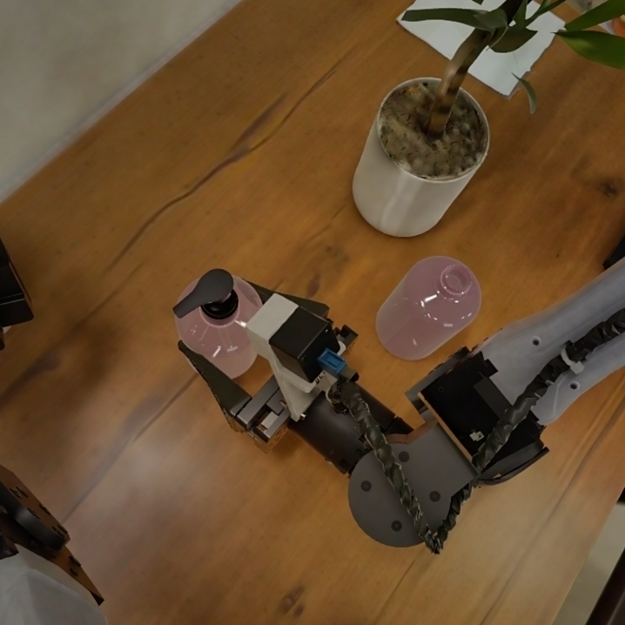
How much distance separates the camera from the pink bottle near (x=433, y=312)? Measured from the camera, the pink bottle near (x=433, y=312) is 480 millimeters away.
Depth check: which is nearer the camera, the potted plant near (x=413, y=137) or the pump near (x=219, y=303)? Comparing the potted plant near (x=413, y=137) and the pump near (x=219, y=303), the smaller distance from the camera belongs to the pump.
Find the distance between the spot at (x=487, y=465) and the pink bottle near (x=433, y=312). The 3D distance between the spot at (x=487, y=465) and the pink bottle near (x=433, y=312) comes to 123 millimeters.
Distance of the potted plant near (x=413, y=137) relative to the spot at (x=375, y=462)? The straight-line distance between the spot at (x=375, y=462) and the potted plant near (x=413, y=137) is 304 millimeters.
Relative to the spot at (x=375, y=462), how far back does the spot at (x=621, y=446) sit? Subtracting the depth of the spot at (x=375, y=462) from that of the spot at (x=621, y=446) gives 237 millimeters.
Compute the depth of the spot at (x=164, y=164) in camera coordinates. The camera sees the spot at (x=164, y=164) at a depth of 602 millimeters.
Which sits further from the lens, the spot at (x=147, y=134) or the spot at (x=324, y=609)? For the spot at (x=324, y=609) versus the spot at (x=147, y=134), the deeper object is the spot at (x=147, y=134).
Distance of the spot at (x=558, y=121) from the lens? The camera is separated from the spot at (x=558, y=121) by 699 millimeters.
